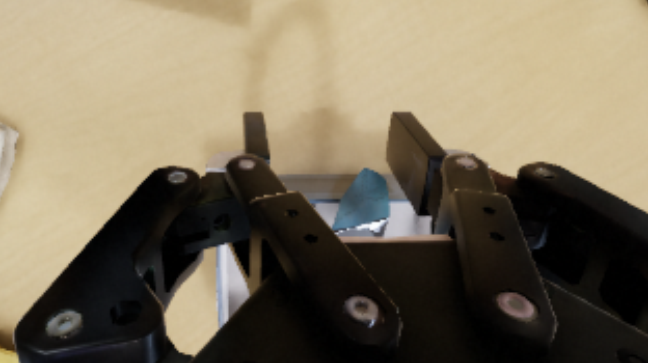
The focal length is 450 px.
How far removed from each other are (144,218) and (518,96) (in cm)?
32.8

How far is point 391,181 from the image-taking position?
34.2cm

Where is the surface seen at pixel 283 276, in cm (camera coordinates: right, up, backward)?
(-0.9, -1.8, -9.2)

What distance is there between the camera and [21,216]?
0.318m

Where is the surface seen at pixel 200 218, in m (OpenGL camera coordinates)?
(-0.033, -0.009, -0.116)

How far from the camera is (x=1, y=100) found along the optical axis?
11.27 inches

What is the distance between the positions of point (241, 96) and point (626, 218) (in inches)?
9.88

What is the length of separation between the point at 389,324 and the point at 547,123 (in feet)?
1.116

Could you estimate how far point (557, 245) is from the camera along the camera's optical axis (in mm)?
142

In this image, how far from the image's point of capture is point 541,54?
35.1 centimetres

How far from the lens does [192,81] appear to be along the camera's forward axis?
0.308m

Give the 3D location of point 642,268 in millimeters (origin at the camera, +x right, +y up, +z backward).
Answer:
(65, -16, -111)

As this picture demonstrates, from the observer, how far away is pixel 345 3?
31.0cm

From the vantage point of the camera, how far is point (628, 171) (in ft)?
1.304

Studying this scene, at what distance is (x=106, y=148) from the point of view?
313 millimetres
